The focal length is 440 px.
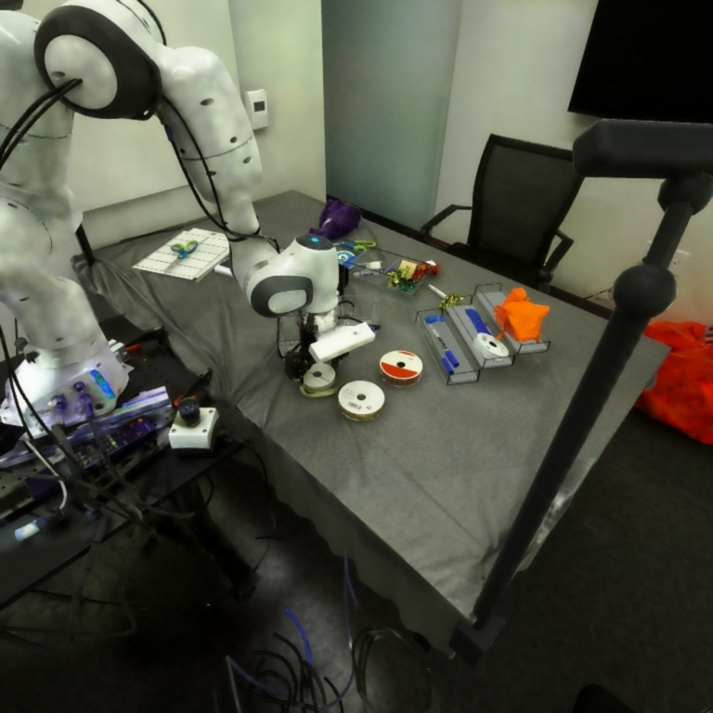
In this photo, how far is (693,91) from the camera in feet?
5.507

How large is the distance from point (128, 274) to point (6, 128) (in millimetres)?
865

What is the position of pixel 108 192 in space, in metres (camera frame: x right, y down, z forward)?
(-0.796, -0.525, 1.418)

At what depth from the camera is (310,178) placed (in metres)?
1.976

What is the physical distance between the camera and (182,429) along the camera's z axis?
82.9 centimetres

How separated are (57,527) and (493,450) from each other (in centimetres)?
78.9

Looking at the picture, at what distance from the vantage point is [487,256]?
6.773 ft

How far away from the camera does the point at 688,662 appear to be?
1.232 m

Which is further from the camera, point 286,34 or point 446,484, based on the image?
point 286,34

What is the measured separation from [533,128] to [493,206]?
600 mm

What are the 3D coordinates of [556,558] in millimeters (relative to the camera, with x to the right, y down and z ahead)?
(654, 660, 1447)

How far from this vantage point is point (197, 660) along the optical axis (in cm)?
120.9

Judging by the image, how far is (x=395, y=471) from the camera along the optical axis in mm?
834

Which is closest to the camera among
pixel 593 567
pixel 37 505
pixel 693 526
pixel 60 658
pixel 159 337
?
pixel 37 505

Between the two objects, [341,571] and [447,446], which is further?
[341,571]

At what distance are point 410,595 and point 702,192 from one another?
0.711 meters

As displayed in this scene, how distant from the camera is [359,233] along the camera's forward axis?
5.291ft
